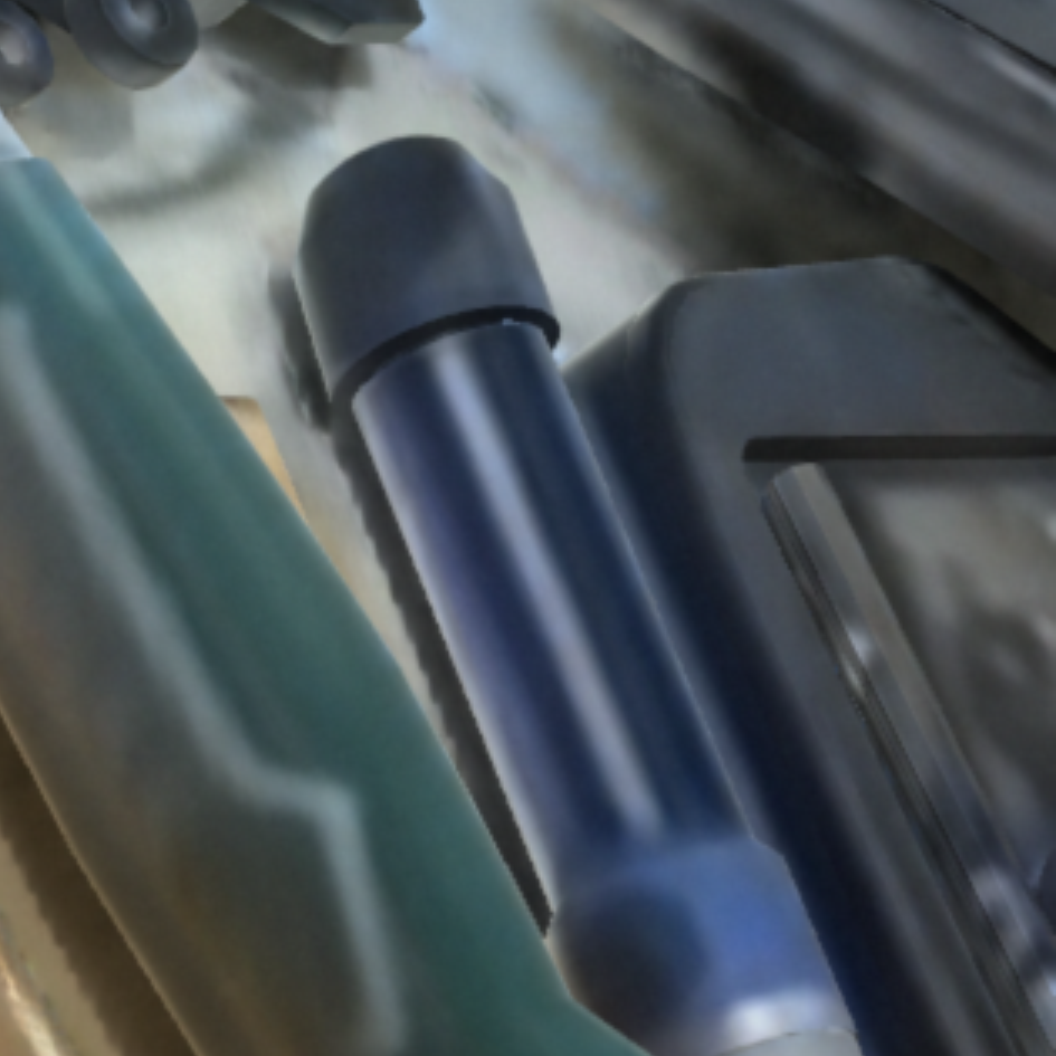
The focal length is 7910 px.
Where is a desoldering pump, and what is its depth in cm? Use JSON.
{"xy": [695, 970], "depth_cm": 58.3}
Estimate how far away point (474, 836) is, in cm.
53.9
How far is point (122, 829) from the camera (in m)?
0.540
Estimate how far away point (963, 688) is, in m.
0.621
